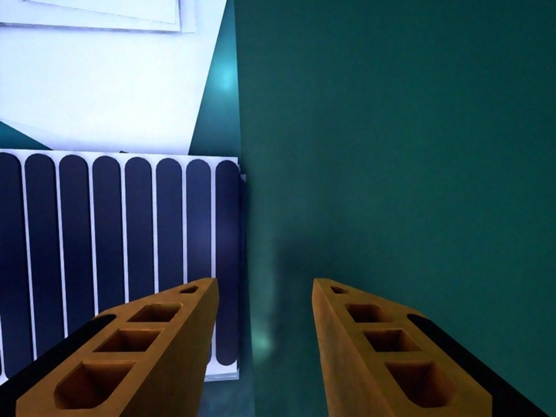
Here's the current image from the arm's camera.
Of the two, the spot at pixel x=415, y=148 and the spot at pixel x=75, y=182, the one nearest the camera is the spot at pixel x=75, y=182.
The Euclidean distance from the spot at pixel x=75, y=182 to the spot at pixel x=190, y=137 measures 0.059 m.
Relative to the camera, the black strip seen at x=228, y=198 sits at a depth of 0.123 m.
